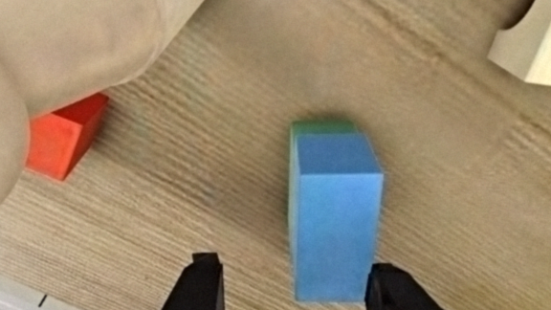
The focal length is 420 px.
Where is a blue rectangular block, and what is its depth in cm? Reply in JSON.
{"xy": [341, 229], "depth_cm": 14.2}
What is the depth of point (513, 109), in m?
0.185
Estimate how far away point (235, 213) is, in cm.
21.4
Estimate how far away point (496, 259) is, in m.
0.224
